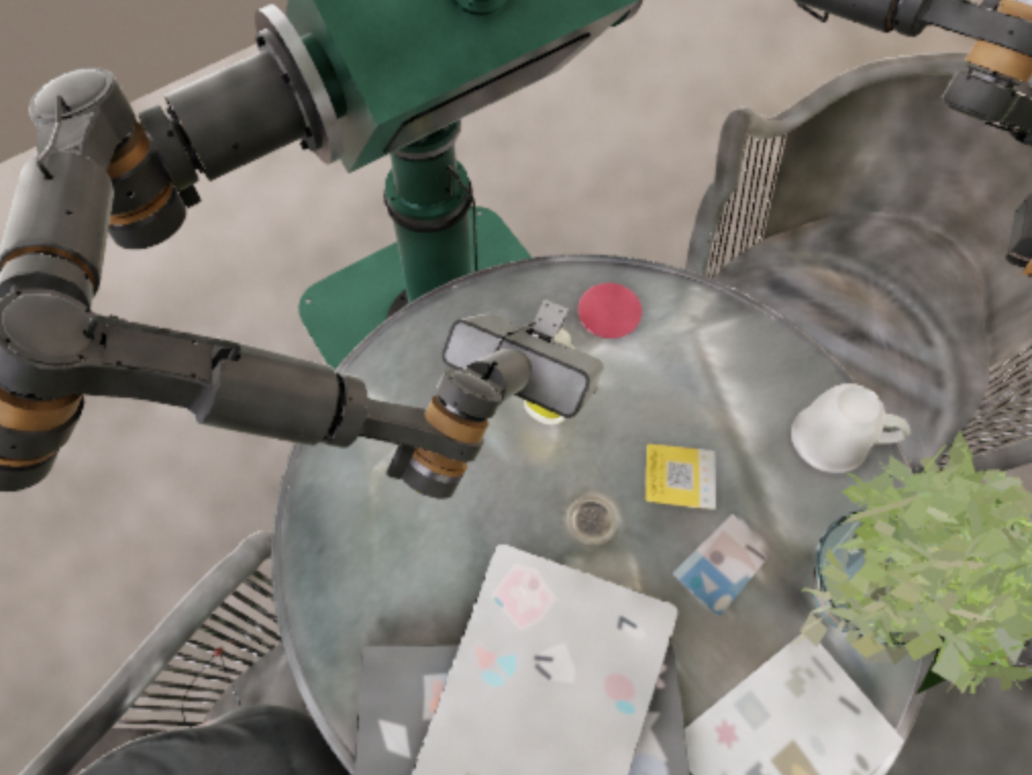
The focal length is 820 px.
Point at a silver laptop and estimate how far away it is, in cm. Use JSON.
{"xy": [588, 657], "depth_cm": 89.4}
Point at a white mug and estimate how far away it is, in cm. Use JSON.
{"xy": [843, 415], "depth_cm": 95.2}
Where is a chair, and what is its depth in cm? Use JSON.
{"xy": [867, 223], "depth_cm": 152.9}
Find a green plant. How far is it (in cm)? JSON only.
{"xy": [882, 584], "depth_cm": 83.7}
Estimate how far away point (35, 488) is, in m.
1.86
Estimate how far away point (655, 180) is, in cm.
216.0
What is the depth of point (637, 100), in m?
2.29
